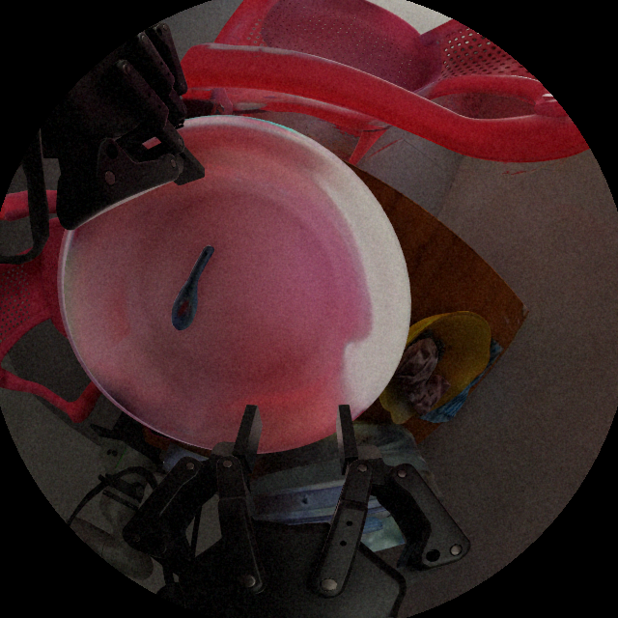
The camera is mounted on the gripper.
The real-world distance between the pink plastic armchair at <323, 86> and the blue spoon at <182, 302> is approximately 26 cm.
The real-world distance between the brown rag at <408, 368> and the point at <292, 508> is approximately 22 cm.
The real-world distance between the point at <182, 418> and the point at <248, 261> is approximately 21 cm.
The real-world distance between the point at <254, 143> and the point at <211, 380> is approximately 29 cm.
